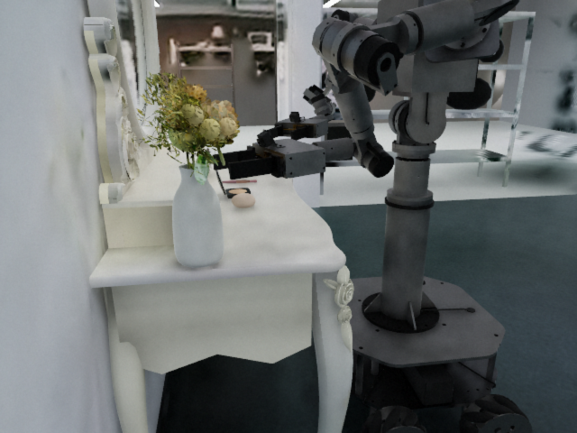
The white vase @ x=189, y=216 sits 725mm from the camera.
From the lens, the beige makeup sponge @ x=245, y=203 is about 1085mm away.
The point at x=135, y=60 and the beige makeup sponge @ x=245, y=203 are 474mm apart.
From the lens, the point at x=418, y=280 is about 1334mm away.
